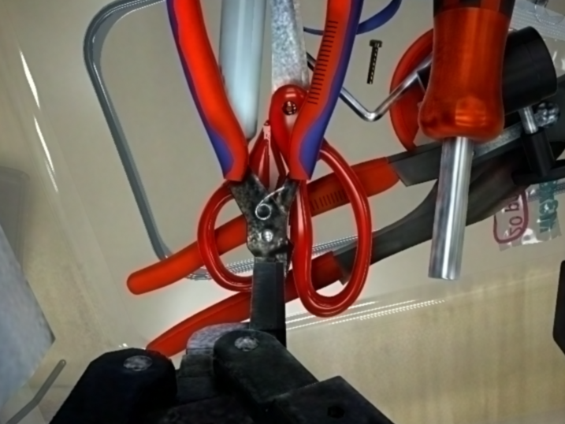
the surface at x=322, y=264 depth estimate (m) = 0.301
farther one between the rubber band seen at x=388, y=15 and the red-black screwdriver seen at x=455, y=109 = rubber band
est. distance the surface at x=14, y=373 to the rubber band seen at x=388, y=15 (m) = 0.194
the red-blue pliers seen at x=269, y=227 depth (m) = 0.269
